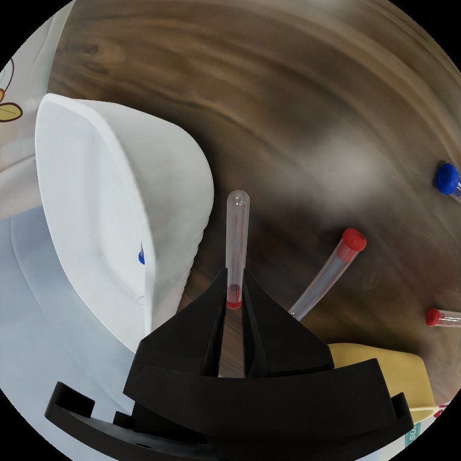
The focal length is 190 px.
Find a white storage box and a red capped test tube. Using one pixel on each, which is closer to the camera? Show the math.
White storage box: at (145, 191), depth ~ 5.6 cm
Red capped test tube: at (235, 271), depth ~ 10.9 cm
Compare the depths: 5.6 < 10.9
Answer: white storage box
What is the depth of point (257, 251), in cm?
12.0
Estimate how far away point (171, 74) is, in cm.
9.0
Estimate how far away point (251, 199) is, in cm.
10.7
